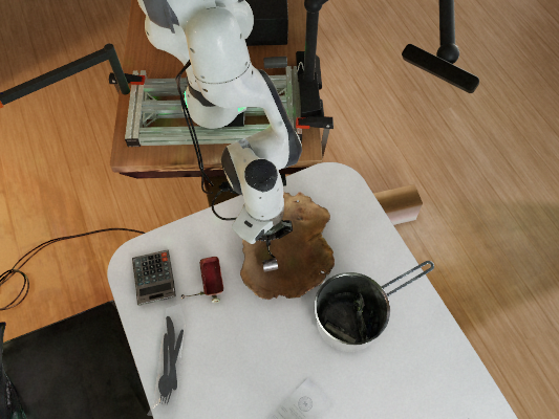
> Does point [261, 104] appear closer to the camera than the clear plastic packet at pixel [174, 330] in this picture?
yes
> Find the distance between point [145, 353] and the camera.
4.6 ft
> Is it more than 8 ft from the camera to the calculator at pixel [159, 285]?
no
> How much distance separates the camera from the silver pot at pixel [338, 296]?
4.8 ft
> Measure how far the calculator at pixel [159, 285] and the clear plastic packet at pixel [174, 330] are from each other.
0.4 ft
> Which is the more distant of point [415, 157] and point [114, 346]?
point [415, 157]
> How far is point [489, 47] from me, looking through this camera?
9.3 ft
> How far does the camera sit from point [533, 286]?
7.3 ft
